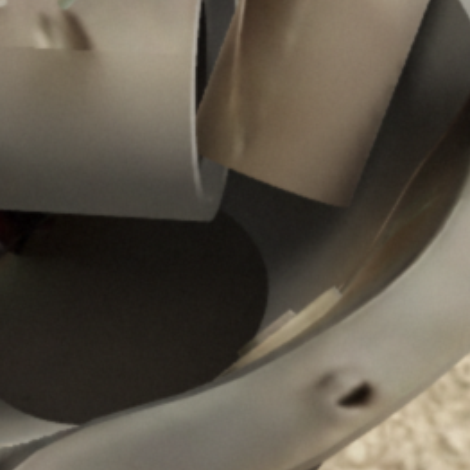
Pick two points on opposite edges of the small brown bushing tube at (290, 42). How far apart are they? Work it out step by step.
Real span ≈ 6.3 cm
Edge pixels: (231, 20), (396, 82)
Span in the image = √((396 - 231)² + (82 - 20)²) = 176 px
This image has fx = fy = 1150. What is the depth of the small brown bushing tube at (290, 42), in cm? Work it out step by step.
Depth = focal length · real span / span in the image = 1150 · 6.3 / 176 = 41.2 cm
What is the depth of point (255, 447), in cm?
28.8
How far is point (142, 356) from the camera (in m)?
0.45
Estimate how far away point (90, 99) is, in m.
0.39
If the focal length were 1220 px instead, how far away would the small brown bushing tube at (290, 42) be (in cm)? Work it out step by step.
Depth = focal length · real span / span in the image = 1220 · 6.3 / 176 = 43.7 cm
